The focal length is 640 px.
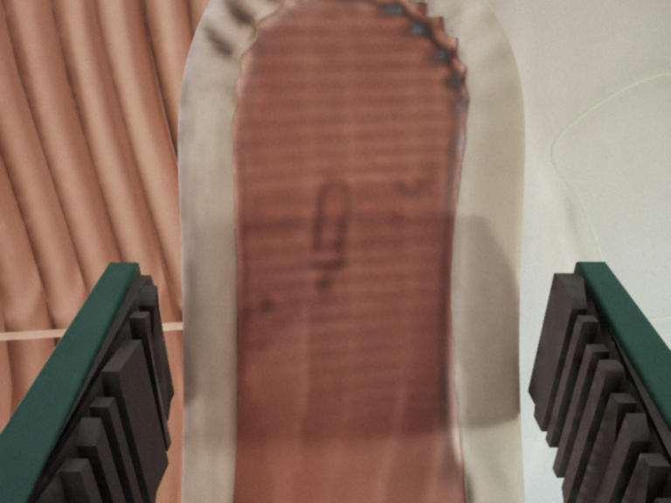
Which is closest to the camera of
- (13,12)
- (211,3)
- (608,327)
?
(608,327)

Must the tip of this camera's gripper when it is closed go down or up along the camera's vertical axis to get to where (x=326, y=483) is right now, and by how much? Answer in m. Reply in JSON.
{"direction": "down", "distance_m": 0.022}

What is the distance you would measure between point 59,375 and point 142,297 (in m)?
0.016

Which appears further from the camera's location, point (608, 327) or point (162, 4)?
point (162, 4)

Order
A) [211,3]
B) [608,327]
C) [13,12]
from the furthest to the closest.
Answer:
1. [13,12]
2. [211,3]
3. [608,327]

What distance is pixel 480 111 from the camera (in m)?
0.102

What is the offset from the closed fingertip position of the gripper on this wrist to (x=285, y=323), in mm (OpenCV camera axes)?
(-11, -1, 3)

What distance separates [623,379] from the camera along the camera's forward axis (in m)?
0.071

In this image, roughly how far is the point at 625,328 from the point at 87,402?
6.2 cm

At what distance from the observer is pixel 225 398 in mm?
97

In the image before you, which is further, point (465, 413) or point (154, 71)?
point (154, 71)

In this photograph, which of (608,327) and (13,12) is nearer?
(608,327)

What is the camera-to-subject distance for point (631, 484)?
65mm

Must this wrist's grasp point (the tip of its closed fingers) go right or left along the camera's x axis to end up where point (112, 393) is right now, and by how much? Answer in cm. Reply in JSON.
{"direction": "left", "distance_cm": 2.8}

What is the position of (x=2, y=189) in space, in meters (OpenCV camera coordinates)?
(-0.075, -0.014, 0.145)

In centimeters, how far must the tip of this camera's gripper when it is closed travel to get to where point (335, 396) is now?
1.0

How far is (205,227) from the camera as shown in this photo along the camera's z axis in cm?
9.8

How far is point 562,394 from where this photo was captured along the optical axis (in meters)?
0.085

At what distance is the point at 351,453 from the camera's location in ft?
0.314

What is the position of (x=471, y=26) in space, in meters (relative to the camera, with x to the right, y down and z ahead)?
(0.022, -0.036, 0.103)

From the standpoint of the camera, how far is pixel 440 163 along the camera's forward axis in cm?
10.1

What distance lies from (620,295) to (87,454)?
66mm

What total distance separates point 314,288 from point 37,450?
0.152 ft

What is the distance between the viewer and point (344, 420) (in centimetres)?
9.6

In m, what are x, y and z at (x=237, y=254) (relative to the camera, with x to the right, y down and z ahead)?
(-0.015, 0.000, 0.099)

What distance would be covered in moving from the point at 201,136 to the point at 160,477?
50mm
